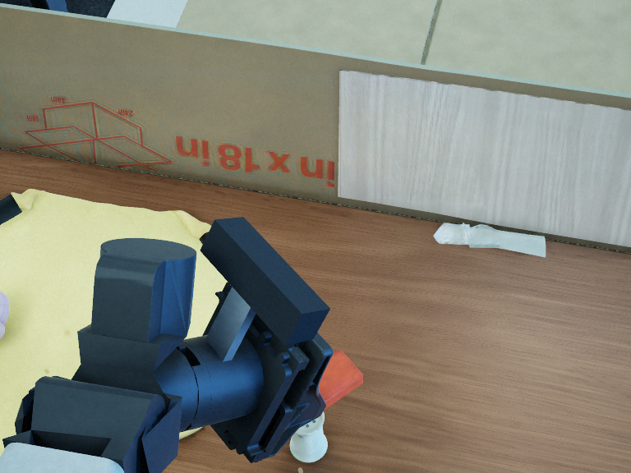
Query: Work out whether the surface at (271, 272) or the surface at (577, 320) is the more distant one. Answer in a sentence.
Result: Out of the surface at (271, 272) and the surface at (577, 320), the one further from the camera is the surface at (577, 320).
Query: From the surface at (577, 320), how far is the surface at (164, 73)? In cm, please. Answer in a sentence.
Result: From the surface at (577, 320) to the surface at (164, 73) it is 40.8 cm.
Query: Which object lies further away from the lens, the surface at (227, 461) or the surface at (135, 188)? Answer in a sentence.
Result: Measured from the camera, the farther of the surface at (227, 461) and the surface at (135, 188) is the surface at (135, 188).
Query: Depth of the surface at (389, 244) from the viewer? In cm, please. Answer in a sentence.
Result: The surface at (389, 244) sits 104.2 cm from the camera.
Query: Distance of the surface at (236, 312) from the lens? In cm, please. Answer in a sentence.
Result: The camera's distance to the surface at (236, 312) comes out to 73.1 cm.
